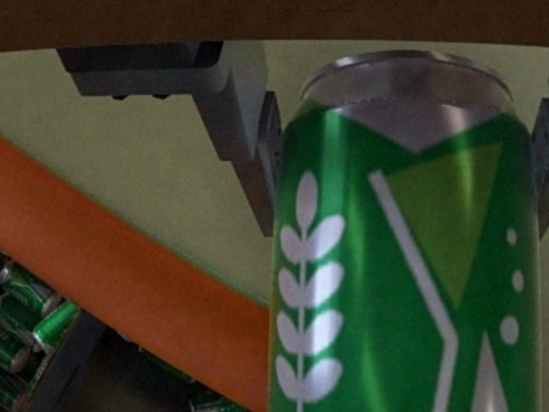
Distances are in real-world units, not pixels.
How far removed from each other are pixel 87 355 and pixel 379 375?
1036 millimetres

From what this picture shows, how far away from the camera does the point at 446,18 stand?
0.076 metres

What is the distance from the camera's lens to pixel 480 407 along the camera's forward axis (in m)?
0.104

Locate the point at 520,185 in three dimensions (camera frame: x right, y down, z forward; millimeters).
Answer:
(51, -4, 119)

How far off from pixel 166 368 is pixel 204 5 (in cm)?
100.0

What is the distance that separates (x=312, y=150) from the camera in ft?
0.411

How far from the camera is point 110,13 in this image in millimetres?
83

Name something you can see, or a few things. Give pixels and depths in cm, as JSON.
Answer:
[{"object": "green can", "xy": [367, 311], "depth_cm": 11.0}]

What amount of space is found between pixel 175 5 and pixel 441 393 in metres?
0.079

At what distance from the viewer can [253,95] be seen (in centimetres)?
12.3

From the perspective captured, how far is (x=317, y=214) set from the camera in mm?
121

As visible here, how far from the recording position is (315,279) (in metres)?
0.118

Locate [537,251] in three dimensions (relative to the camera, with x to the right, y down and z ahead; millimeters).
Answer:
(57, 10, 123)

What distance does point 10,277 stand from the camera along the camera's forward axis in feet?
3.356

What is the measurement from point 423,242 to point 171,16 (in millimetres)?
61
